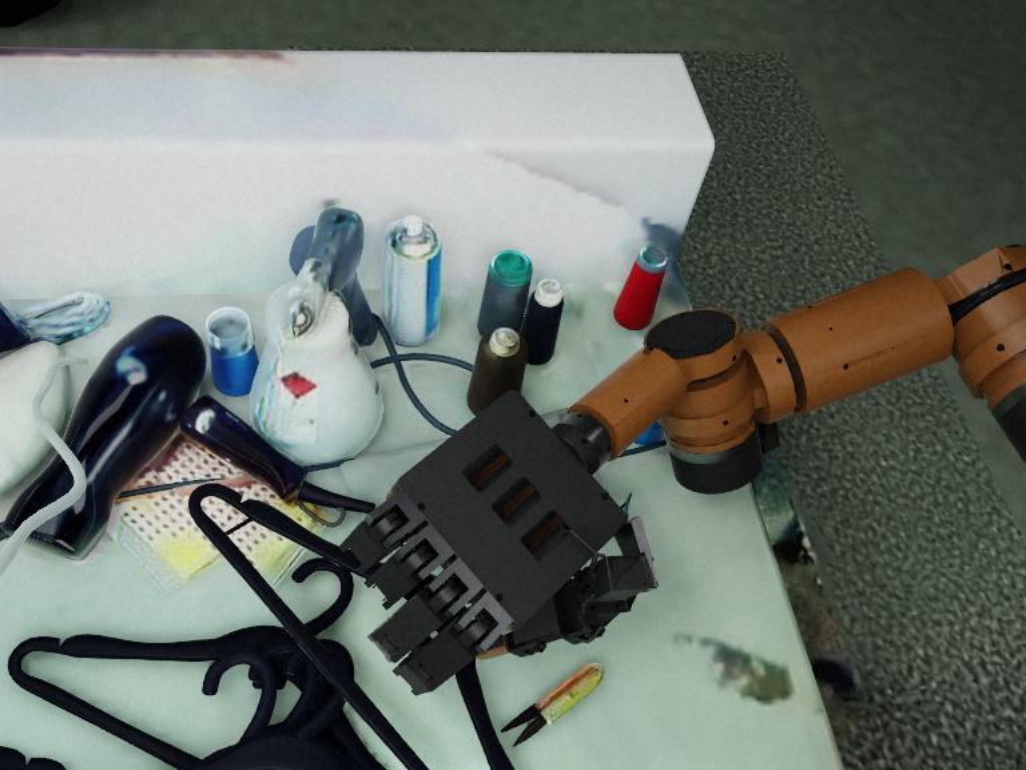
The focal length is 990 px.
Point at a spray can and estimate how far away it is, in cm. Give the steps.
Position in the image: (406, 292)
Edge pixels: (382, 280), (440, 282)
Size in the image = sqrt((440 - 382)^2 + (282 - 280)^2) = 58 px
Physical size: about 5.5 cm
Depth = focal length * physical size / size in the image = 990 * 5.5 / 58 = 93.9 cm
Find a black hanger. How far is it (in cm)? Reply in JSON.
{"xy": [326, 659], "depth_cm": 68.8}
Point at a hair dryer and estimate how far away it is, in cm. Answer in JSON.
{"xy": [136, 382], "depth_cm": 83.6}
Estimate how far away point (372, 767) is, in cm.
73.3
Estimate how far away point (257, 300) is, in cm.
99.5
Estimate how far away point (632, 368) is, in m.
0.748
